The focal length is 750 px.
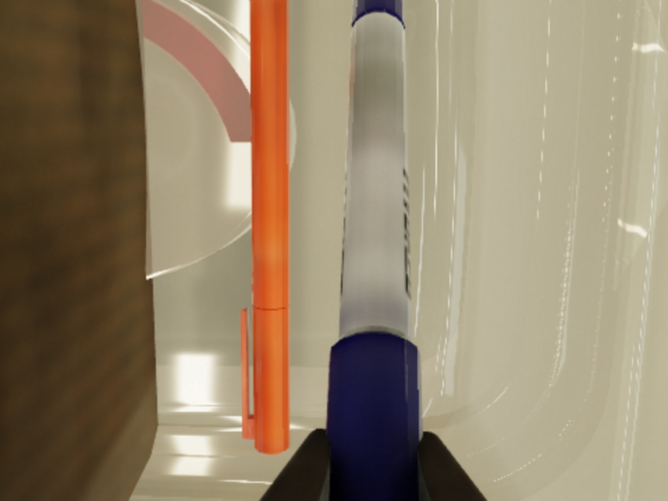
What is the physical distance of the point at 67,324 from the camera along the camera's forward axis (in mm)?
146

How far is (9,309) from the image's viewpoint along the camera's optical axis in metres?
0.123

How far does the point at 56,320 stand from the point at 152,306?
2.39 inches

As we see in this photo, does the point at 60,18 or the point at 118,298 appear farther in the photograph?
the point at 118,298

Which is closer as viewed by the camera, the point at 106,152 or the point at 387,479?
the point at 387,479

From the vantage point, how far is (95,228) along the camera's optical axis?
0.160 meters

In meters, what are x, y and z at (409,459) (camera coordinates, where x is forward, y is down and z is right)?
(0.101, 0.028, 0.010)

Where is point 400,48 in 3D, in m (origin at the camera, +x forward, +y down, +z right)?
(0.152, -0.041, 0.013)

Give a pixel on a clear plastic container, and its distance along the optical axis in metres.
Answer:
[180,212], 0.194 metres

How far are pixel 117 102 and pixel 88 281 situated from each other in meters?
0.043

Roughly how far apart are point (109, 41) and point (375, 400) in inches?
4.20

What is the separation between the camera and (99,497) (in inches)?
6.51

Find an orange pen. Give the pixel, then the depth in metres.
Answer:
(276,39), 0.180 metres

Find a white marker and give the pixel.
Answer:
[370, 131]

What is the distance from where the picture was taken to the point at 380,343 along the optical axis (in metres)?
0.109

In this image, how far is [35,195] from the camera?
131mm

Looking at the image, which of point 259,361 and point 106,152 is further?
point 259,361

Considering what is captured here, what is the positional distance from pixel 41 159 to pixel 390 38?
0.234 ft

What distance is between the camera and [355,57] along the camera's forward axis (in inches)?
5.93

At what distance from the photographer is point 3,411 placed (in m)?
0.122
